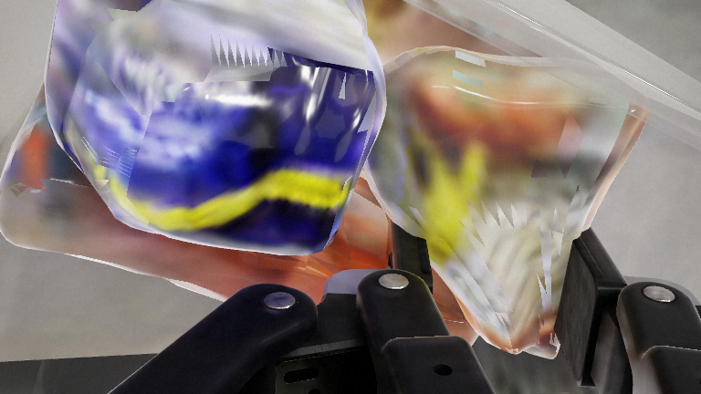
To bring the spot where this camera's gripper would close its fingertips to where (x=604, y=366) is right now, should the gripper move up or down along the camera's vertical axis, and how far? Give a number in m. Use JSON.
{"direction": "down", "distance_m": 0.019}

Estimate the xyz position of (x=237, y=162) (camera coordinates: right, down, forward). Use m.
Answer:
(-0.016, -0.005, 0.111)

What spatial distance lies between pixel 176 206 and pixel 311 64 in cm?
2.9

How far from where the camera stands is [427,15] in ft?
0.663

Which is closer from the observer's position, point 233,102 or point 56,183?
point 233,102

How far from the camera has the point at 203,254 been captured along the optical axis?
163 millimetres

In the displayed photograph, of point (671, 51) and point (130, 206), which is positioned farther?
point (671, 51)

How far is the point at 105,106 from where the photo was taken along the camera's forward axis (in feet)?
0.382

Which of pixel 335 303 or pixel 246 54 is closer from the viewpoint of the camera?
pixel 246 54

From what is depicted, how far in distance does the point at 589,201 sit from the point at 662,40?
117mm

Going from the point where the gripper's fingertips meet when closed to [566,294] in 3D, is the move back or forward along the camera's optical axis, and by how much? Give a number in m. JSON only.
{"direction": "back", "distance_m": 0.020}

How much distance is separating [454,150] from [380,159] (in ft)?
0.046

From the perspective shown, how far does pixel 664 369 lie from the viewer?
0.101 m

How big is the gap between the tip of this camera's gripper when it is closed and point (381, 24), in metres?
0.065

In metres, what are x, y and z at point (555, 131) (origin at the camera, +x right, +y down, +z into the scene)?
(0.037, -0.012, 0.141)

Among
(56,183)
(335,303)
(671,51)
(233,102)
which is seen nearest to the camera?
(233,102)

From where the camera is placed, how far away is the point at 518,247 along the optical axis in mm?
149

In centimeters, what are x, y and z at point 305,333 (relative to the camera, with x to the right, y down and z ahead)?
(-0.7, 2.1, 11.8)

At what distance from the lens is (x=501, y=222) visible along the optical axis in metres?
0.146

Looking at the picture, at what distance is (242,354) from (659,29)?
0.609 feet

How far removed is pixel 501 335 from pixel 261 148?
71 millimetres

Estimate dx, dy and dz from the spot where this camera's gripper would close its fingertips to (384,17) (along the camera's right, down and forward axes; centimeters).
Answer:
(-2.0, -5.7, 2.7)

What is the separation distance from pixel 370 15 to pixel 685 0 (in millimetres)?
103

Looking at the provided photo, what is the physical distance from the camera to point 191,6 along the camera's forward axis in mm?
115

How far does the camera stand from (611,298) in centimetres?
13.5

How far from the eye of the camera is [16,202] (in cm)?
15.1

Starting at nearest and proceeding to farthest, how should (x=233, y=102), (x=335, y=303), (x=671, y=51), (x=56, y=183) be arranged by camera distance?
1. (x=233, y=102)
2. (x=335, y=303)
3. (x=56, y=183)
4. (x=671, y=51)
